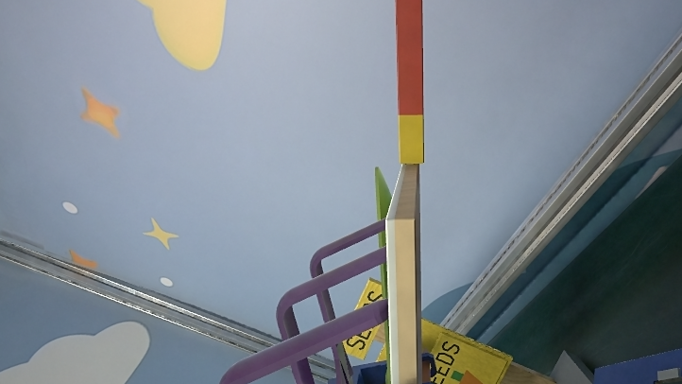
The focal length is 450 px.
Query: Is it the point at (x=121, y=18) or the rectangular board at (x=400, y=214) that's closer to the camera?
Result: rectangular board at (x=400, y=214)
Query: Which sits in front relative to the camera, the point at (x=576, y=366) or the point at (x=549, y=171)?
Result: point at (x=576, y=366)
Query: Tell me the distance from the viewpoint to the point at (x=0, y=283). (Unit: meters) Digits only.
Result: 0.867
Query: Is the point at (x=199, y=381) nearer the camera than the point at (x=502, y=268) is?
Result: no
